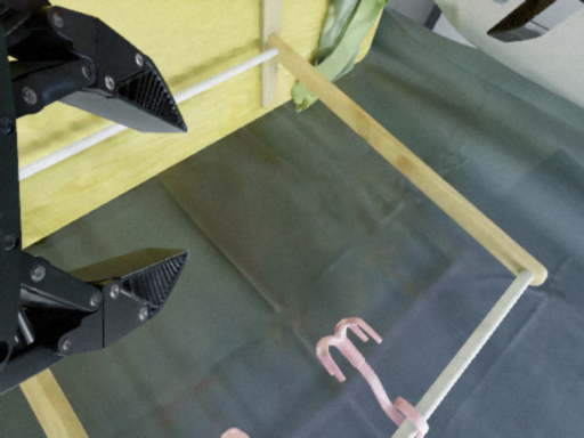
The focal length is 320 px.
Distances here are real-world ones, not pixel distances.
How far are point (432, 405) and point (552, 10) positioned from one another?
0.361 metres

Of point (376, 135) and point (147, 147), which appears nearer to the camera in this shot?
point (376, 135)

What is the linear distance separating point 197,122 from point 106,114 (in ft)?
1.309

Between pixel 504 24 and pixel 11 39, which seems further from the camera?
pixel 504 24

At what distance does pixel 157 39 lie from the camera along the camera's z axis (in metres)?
0.375

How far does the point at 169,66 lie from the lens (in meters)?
0.412

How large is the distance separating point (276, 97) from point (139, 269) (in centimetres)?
54.9

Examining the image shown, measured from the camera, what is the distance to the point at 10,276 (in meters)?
0.068

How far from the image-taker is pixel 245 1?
0.420 m

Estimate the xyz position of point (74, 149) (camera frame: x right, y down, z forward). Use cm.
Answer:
(-24.4, -7.8, 36.4)

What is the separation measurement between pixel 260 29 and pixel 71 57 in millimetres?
421

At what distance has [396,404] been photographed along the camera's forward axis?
280mm

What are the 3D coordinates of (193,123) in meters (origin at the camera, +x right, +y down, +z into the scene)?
(-0.158, -0.152, 0.518)

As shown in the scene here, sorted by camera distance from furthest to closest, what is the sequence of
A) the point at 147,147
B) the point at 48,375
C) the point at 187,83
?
the point at 147,147
the point at 187,83
the point at 48,375

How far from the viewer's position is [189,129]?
20.55 inches

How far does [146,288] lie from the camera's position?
0.144 meters

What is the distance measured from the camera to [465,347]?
31.7 cm
